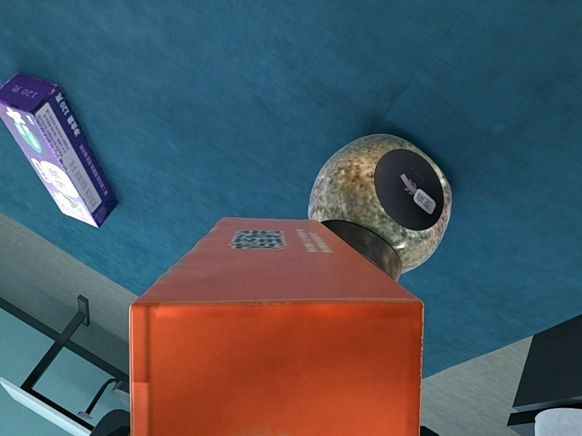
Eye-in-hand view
Distance of pixel [389, 269] from the lens in m? -> 0.371
What's the z-distance of pixel [74, 120] from the camera in m? -> 0.612
closer one? pixel [364, 370] / the purple toothpaste box @ [55, 129] -> pixel [364, 370]
Check whether the distance from the camera to pixel [407, 366] exceeds 0.2 metres. True or false? -> False
